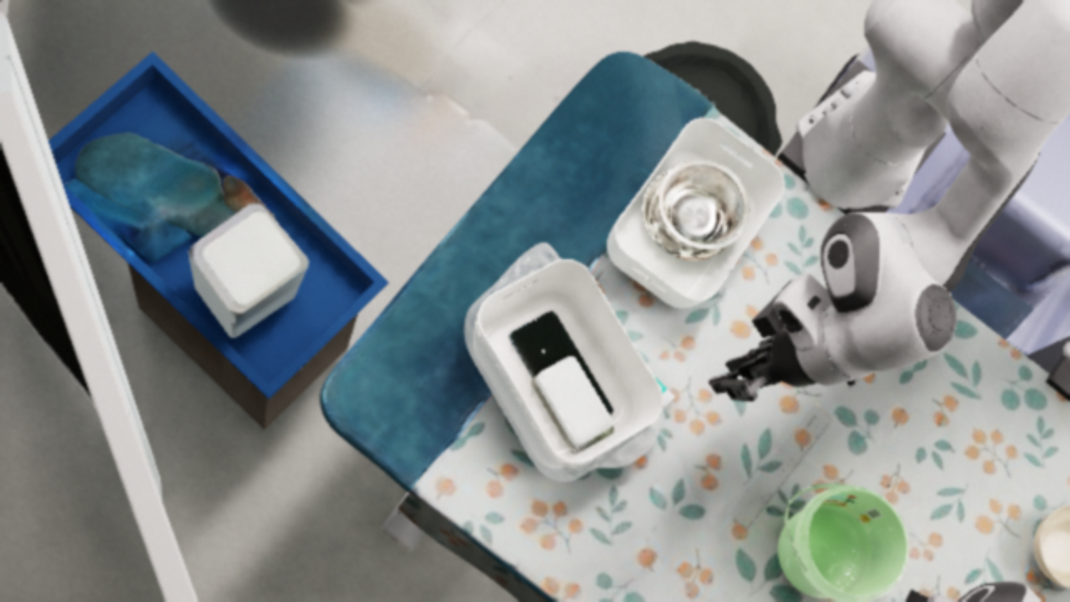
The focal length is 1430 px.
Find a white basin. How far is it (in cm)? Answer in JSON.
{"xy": [686, 275], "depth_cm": 198.5}
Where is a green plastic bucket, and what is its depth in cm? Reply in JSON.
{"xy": [856, 556], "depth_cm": 192.3}
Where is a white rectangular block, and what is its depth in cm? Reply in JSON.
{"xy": [572, 388], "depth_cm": 185.6}
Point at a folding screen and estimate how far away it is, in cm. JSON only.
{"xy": [66, 316], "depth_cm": 79.4}
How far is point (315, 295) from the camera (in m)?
2.242
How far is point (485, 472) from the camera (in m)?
1.855
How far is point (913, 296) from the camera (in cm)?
152.7
